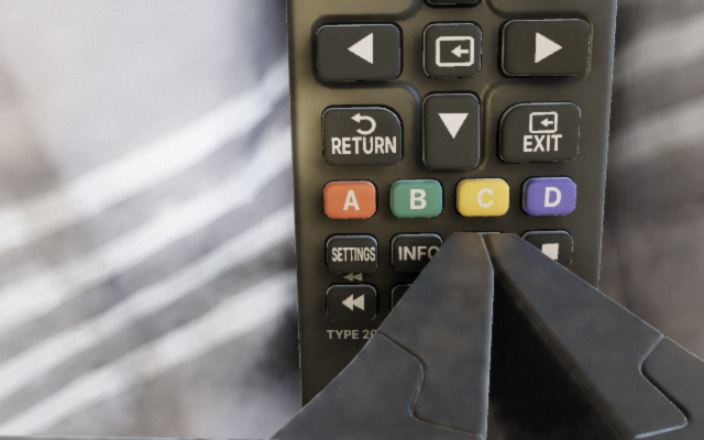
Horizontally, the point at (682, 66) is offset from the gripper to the right.
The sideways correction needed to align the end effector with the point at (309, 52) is 2.3 centimeters to the left.
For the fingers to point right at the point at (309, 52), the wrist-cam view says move up.
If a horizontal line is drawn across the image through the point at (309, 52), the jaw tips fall below it.
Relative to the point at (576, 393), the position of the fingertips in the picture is higher.
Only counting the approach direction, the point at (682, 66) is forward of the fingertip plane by 1.2 centimeters.
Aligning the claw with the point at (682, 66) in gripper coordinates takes 2.7 centimeters to the right and 2.5 centimeters up.
